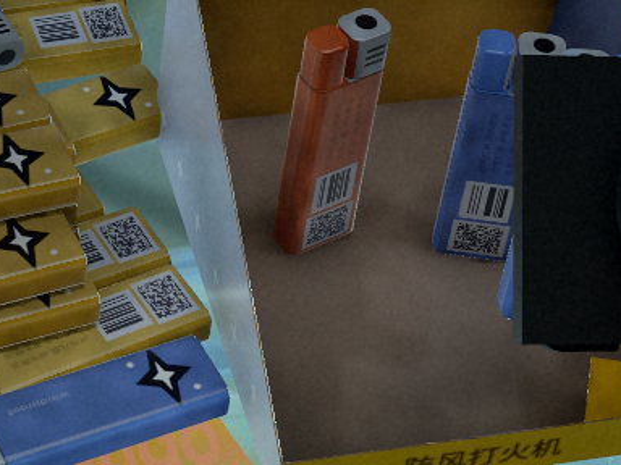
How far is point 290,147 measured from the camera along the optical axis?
2.345ft

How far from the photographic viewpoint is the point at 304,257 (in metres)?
0.742

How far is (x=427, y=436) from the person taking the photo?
0.699 m

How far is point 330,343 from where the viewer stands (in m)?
0.719

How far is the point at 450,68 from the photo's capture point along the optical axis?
2.588 feet

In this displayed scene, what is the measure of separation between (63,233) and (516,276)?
17.2 cm

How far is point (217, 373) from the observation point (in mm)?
692

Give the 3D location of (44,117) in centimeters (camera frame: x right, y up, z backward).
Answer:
(-7.7, 3.3, -71.9)

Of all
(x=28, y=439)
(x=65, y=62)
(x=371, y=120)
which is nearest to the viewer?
(x=28, y=439)

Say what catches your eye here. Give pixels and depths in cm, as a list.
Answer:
- orange lighter (346, 118): 70.7 cm

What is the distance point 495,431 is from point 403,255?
0.070 meters

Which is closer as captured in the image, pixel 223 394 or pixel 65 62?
pixel 223 394

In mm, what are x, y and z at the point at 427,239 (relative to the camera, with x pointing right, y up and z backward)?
(35, -2, -753)

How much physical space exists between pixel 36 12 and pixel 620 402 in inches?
8.91

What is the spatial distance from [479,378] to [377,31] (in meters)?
0.106

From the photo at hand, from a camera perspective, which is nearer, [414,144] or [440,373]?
[440,373]

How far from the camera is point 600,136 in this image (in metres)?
0.562

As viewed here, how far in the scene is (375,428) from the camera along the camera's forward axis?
0.699 m
